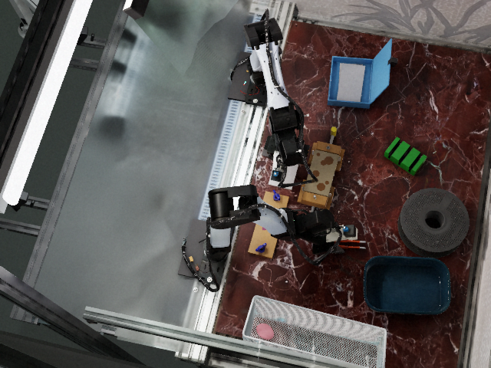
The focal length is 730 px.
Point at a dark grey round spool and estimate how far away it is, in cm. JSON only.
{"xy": [416, 231], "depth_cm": 215.2}
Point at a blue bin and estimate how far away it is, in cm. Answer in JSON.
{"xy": [406, 294], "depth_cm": 215.4}
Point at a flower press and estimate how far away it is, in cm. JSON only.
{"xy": [319, 202], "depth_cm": 220.9}
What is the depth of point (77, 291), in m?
2.223
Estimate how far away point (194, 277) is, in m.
2.204
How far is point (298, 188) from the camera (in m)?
2.300
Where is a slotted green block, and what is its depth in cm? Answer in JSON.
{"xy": [408, 159], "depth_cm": 227.0}
